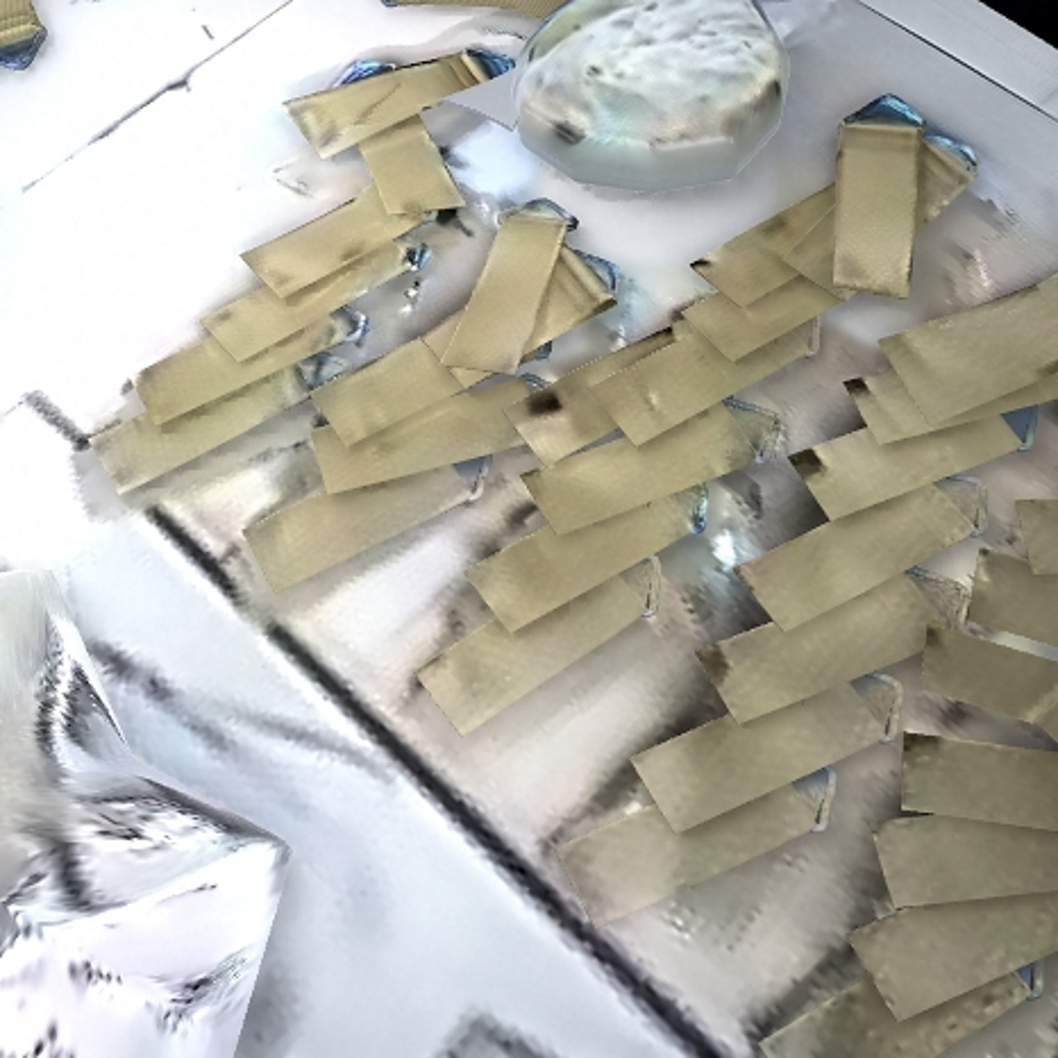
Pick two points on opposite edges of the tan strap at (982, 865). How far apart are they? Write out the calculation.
Real size ≈ 3.5 cm
Endpoints: (978, 819), (986, 898)
Size in pixels = √((986 − 978)² + (898 − 819)²) = 79 px
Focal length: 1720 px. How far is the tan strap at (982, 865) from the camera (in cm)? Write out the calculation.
Distance = focal length × real size / size in pixels = 1720 × 3.5 / 79 = 76.2 cm
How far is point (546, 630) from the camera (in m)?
0.801
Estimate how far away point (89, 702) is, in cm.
77.2
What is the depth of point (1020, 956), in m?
0.704
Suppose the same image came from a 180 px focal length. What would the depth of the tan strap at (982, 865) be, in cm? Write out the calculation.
Distance = focal length × real size / size in pixels = 180 × 3.5 / 79 = 8.0 cm
